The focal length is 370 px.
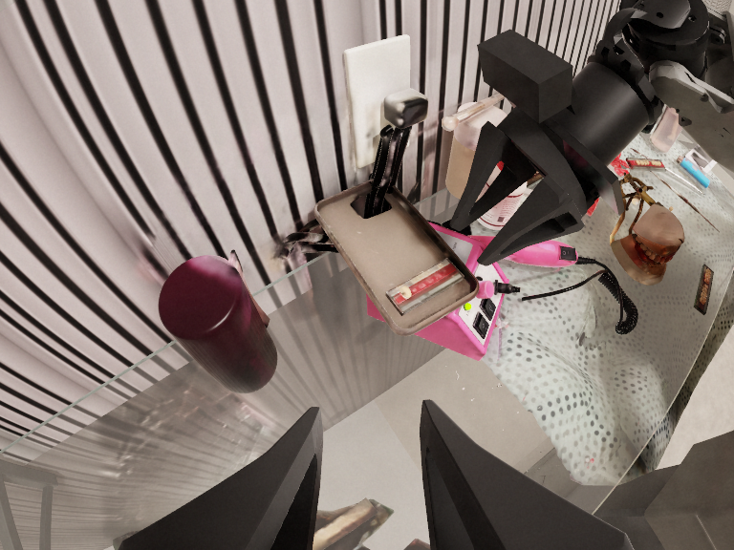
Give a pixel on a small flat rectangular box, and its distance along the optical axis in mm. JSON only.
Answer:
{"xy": [416, 295], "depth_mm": 278}

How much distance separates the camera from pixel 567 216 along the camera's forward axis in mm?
220

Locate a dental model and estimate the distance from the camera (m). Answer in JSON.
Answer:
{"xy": [657, 243], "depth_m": 0.307}

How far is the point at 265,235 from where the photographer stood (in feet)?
1.089

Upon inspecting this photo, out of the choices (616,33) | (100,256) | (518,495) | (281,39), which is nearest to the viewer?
(518,495)

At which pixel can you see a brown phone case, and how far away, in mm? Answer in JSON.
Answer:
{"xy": [399, 244], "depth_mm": 311}

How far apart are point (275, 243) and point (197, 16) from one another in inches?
8.65

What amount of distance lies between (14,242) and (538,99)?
32.6cm

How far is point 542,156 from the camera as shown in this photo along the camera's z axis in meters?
0.195

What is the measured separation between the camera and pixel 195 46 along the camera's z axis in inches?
7.13

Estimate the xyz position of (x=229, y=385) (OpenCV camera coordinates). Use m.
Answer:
(-0.110, 0.089, 0.275)

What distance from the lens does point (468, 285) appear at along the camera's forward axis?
288 mm

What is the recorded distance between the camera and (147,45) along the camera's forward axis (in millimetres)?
162

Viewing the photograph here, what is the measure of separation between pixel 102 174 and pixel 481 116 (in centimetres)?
34.1

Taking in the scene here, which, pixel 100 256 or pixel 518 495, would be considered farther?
pixel 100 256

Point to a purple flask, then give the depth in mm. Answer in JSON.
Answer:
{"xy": [205, 300], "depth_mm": 223}

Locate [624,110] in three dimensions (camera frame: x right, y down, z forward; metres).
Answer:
(0.154, -0.099, 0.169)

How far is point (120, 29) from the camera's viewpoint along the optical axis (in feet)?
0.473

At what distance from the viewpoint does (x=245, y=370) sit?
0.263m

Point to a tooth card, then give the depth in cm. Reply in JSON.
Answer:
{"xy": [704, 290], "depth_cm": 33.4}

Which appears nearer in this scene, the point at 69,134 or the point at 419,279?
the point at 69,134

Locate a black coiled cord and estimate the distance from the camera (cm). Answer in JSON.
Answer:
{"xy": [627, 324], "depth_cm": 31.2}

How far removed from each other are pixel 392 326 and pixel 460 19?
0.917 feet
